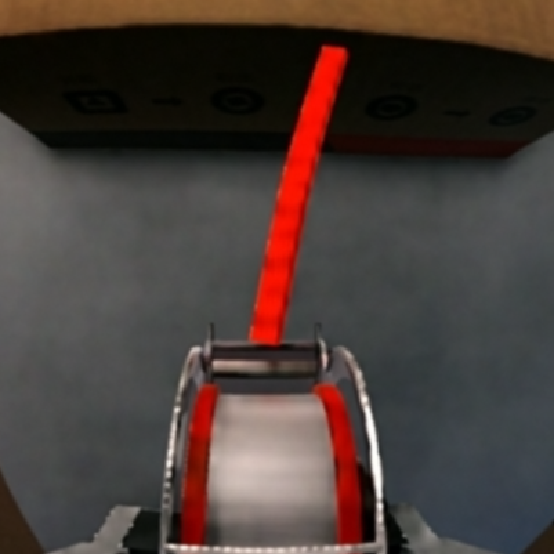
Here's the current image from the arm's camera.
Which way, and how far, should the hand shift sideways to be centered on the cardboard box near column 55, row 2?

6.6 centimeters to the left or so.

Along the direction of approach, how far does the cardboard box near column 55, row 2 lie ahead of the tips?

Looks like 4.1 centimeters.

